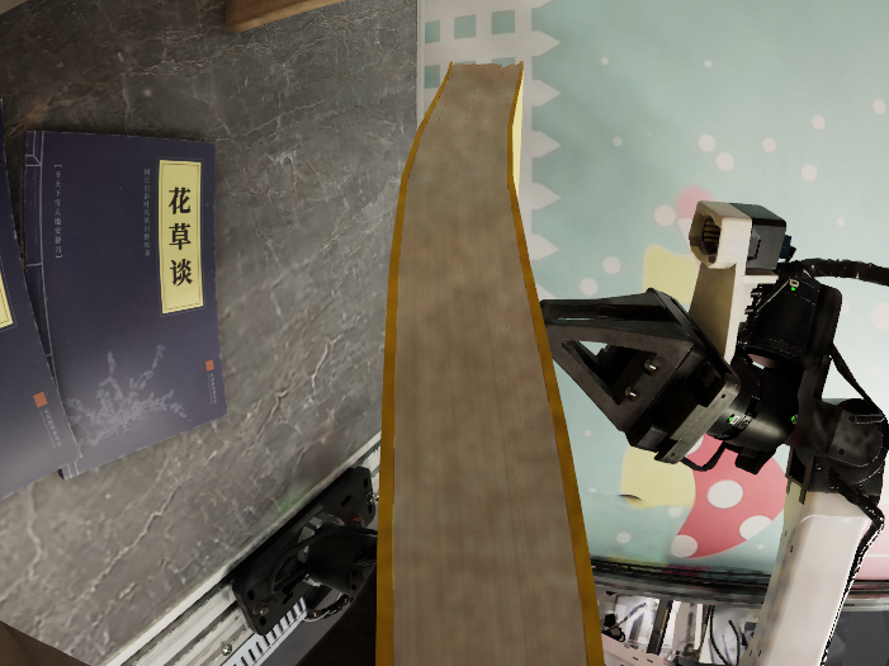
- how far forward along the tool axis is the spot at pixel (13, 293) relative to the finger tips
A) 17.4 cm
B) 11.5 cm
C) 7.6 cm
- C) 7.6 cm
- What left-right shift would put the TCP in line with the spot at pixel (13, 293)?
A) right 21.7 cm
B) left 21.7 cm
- B) left 21.7 cm
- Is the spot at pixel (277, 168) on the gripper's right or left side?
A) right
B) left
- B) left
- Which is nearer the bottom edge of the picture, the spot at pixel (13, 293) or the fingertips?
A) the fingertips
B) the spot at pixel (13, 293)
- A) the fingertips
